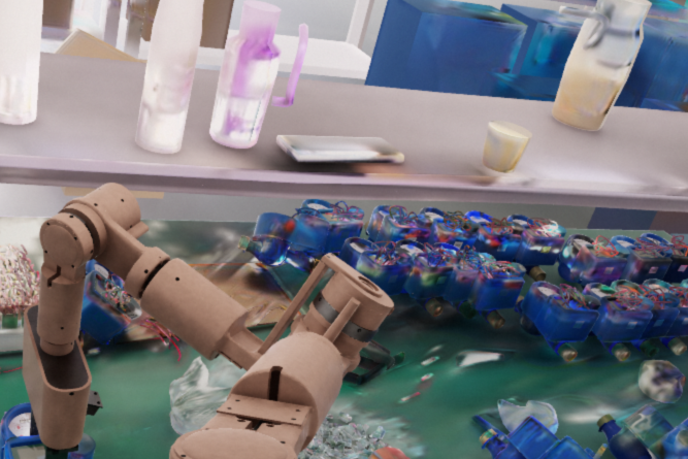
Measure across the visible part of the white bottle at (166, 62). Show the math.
True span ≈ 5.7 cm
Opposite edges: (147, 59), (194, 67)
Span in pixels = √((194 - 147)² + (67 - 59)²) = 48 px
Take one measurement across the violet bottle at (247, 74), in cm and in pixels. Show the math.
True span ≈ 18.1 cm
Opposite edges: (233, 147), (262, 2)
Span in pixels = √((262 - 233)² + (147 - 2)²) = 148 px
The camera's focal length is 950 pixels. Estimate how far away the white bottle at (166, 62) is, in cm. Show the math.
Depth = focal length · true span / span in pixels = 950 · 5.7 / 48 = 112.8 cm
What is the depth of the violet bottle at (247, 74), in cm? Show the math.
Depth = focal length · true span / span in pixels = 950 · 18.1 / 148 = 116.2 cm
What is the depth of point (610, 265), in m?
2.167
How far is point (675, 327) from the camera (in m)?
2.041
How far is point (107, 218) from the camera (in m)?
0.978
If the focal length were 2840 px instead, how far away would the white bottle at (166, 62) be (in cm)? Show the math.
Depth = focal length · true span / span in pixels = 2840 · 5.7 / 48 = 337.2 cm
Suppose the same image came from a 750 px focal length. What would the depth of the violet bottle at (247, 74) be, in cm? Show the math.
Depth = focal length · true span / span in pixels = 750 · 18.1 / 148 = 91.7 cm
